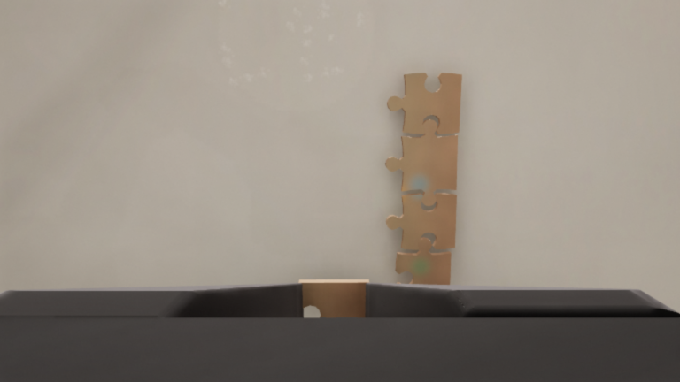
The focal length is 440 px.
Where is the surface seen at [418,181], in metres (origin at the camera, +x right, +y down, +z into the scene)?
(0.025, -0.003, 0.138)

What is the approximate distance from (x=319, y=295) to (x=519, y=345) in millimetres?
82

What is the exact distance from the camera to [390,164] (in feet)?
0.451

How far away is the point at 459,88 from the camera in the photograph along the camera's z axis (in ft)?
0.438

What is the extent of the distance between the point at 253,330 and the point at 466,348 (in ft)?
0.049

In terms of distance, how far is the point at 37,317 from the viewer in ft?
0.107

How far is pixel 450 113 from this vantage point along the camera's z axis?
0.442ft

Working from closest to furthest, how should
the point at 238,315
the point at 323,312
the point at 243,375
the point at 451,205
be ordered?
the point at 243,375 → the point at 238,315 → the point at 323,312 → the point at 451,205

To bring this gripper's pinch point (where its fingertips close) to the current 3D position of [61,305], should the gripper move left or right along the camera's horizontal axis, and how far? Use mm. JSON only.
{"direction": "left", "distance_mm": 20}

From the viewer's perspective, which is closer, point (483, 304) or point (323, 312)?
point (483, 304)

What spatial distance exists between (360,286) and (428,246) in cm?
4.2

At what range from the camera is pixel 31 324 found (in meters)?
0.032

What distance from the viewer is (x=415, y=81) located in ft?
0.436

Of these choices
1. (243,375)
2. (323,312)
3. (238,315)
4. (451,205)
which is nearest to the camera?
(243,375)

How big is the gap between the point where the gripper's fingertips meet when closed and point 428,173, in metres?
0.053

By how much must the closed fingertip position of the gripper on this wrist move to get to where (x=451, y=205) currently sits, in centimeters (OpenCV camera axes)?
(3.7, -2.5, 2.8)

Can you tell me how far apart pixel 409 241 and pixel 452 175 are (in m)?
0.025

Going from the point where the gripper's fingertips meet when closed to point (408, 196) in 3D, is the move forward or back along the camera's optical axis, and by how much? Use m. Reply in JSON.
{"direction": "forward", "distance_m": 0.028}

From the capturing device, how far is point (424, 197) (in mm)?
139

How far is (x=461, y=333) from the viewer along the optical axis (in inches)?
1.22

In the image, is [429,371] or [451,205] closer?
[429,371]

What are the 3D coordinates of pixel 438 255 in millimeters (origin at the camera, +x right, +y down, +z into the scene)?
(32, 21, 143)

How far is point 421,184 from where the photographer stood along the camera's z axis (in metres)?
0.139

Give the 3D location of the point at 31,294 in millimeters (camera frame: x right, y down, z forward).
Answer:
(-26, 9, 36)

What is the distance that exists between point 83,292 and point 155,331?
0.034ft

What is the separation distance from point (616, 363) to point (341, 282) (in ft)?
0.268

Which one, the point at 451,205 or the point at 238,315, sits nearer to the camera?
the point at 238,315
